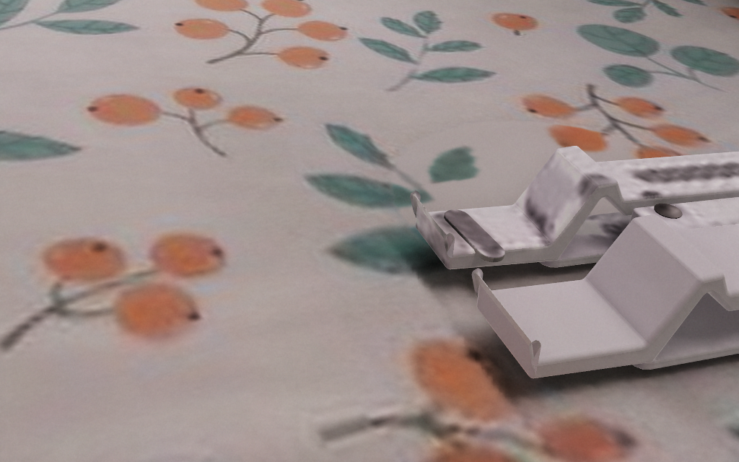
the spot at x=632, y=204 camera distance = 0.248 metres.
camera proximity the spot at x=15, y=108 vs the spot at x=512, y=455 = The spot at x=512, y=455.
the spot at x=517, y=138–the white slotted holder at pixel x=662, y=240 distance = 0.106 metres.
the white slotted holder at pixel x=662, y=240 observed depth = 0.220 metres.
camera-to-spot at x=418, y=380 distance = 0.210 metres.
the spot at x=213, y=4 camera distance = 0.393 metres.
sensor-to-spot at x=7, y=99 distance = 0.300 metres.
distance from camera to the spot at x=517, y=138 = 0.320 metres.
